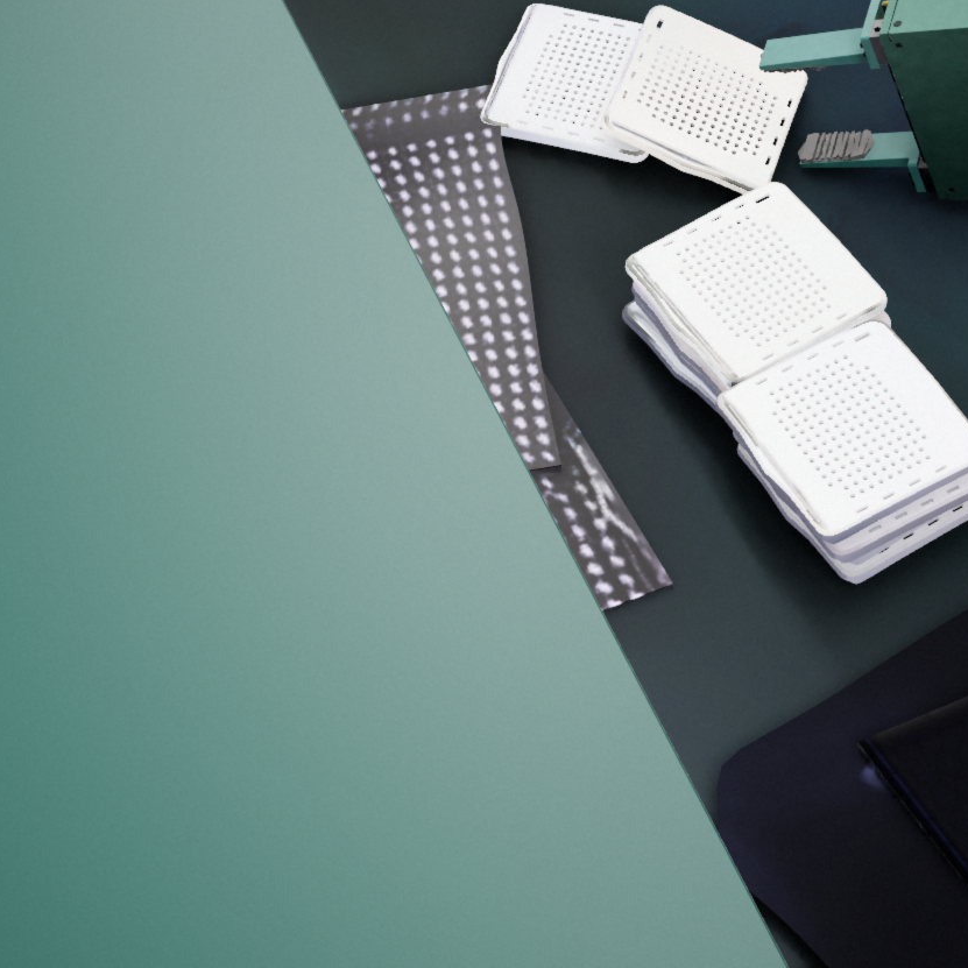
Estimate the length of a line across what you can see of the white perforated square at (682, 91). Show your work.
True size ≈ 11.7 cm
Endpoints: (624, 66), (786, 137)
Apparent size = √((786 − 624)² + (137 − 66)²) = 177 px
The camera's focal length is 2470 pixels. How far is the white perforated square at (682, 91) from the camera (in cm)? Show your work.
Distance = focal length × true size ÷ apparent size = 2470 × 11.7 ÷ 177 = 163.3 cm
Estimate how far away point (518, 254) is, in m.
1.600
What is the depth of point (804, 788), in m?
1.368
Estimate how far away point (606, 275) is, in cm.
159.7
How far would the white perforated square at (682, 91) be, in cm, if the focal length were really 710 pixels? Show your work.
Distance = focal length × true size ÷ apparent size = 710 × 11.7 ÷ 177 = 46.9 cm
